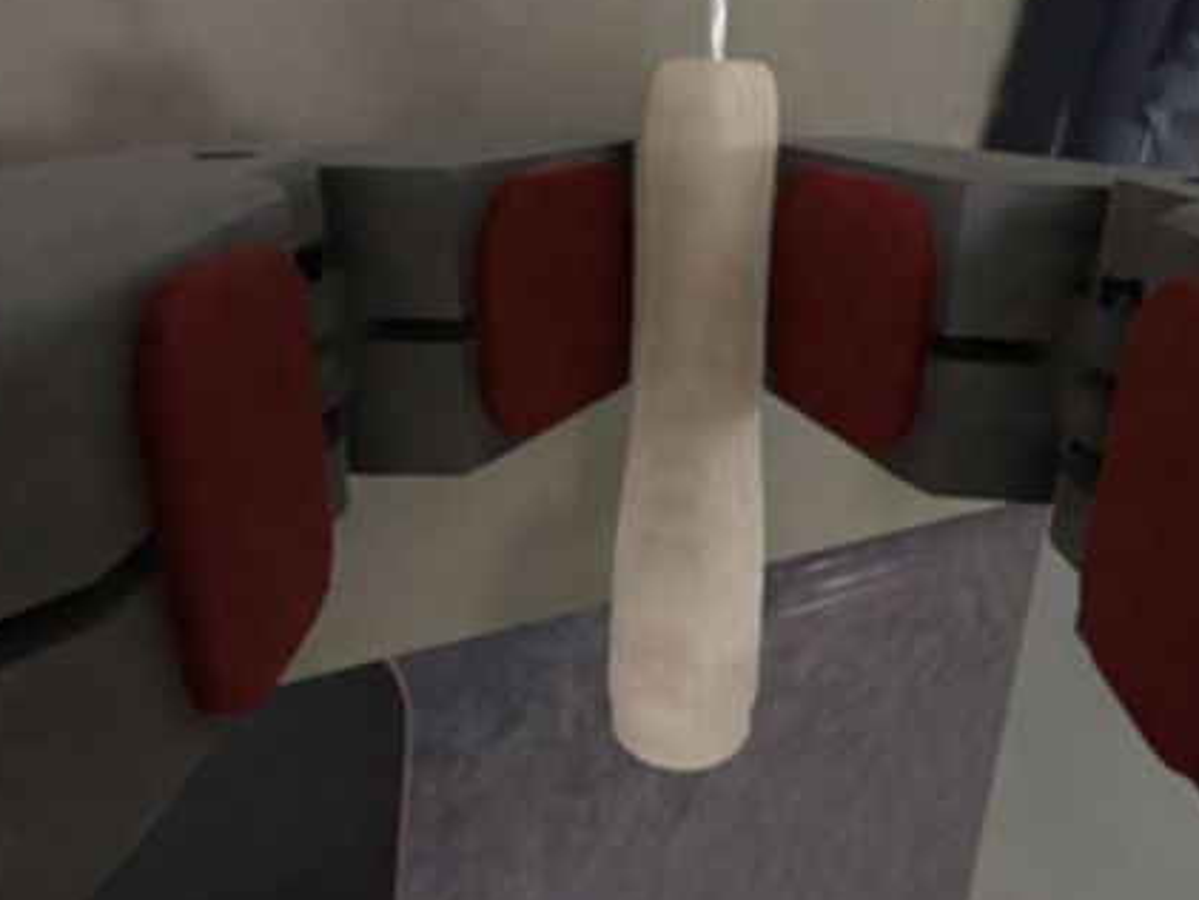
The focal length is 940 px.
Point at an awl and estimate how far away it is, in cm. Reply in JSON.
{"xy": [679, 562], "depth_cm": 12.9}
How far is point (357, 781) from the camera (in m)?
0.53
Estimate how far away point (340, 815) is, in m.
0.53
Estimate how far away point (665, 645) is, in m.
0.13
